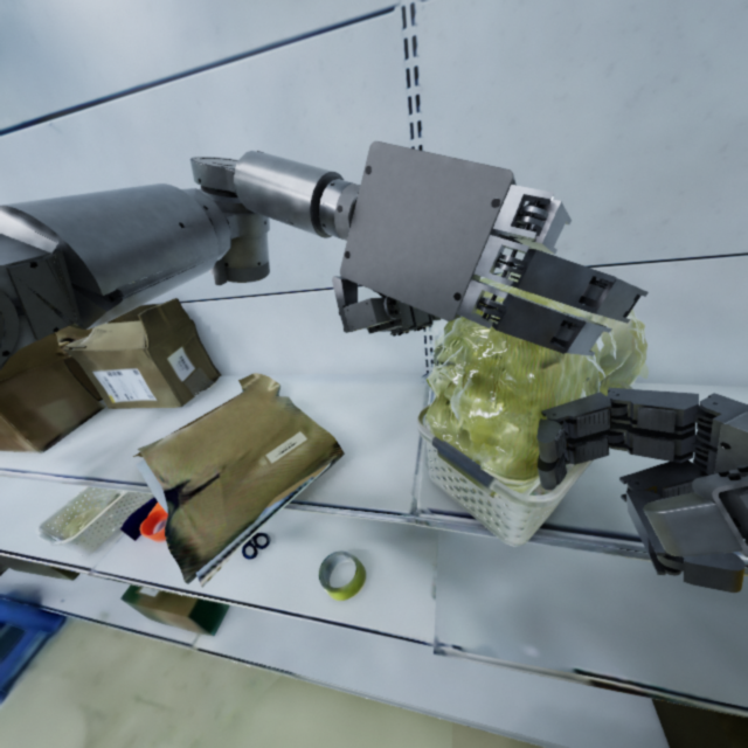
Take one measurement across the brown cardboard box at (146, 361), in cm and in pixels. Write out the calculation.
Actual size ≈ 24.3 cm
Edges: (98, 392), (196, 330)
Size in pixels = √((196 − 98)² + (392 − 330)²) = 116 px
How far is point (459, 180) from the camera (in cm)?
19.3
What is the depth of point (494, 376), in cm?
27.8
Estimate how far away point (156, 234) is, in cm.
20.7
